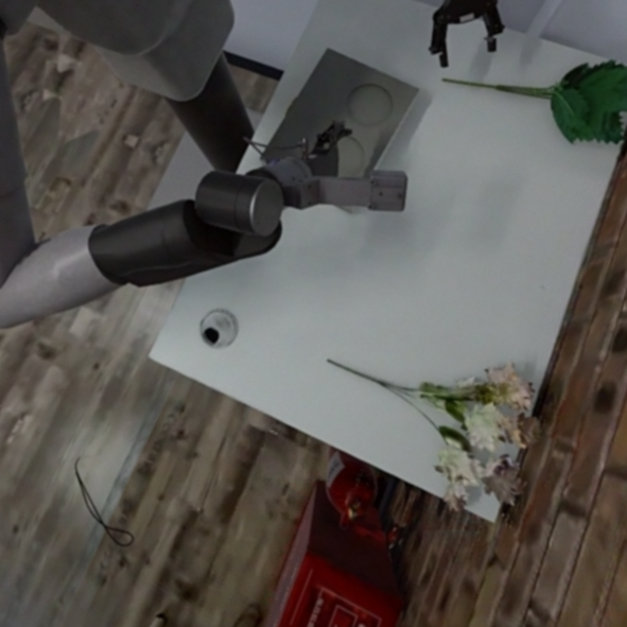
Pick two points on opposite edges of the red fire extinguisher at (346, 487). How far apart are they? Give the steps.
Physical size ≈ 12.4 cm
Edge pixels: (325, 486), (376, 490)
Size in the image = sqrt((376 - 325)^2 + (490 - 486)^2) = 51 px
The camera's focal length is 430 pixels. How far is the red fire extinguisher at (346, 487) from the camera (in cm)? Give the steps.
Depth = focal length * physical size / size in the image = 430 * 12.4 / 51 = 104.5 cm
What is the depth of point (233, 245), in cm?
49.1
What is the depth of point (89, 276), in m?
0.465
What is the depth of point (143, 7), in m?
0.437
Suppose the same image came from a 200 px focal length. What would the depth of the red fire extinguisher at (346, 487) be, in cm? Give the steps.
Depth = focal length * physical size / size in the image = 200 * 12.4 / 51 = 48.6 cm
